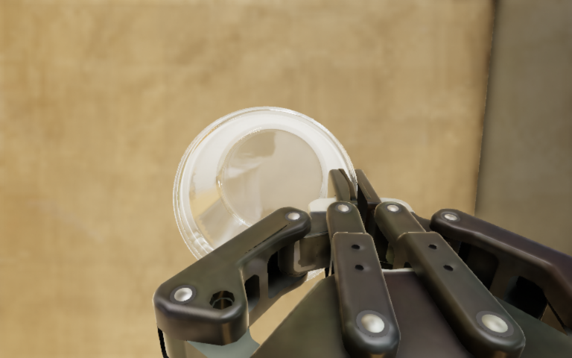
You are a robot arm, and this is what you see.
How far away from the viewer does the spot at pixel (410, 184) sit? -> 22.0 cm.
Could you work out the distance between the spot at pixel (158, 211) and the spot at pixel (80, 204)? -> 5.1 cm.
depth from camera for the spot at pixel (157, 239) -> 23.0 cm.
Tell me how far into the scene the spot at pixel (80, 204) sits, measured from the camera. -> 22.7 cm.
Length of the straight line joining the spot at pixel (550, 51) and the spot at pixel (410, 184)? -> 9.7 cm.
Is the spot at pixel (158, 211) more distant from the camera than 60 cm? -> Nope.
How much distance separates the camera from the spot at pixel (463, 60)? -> 20.7 cm.
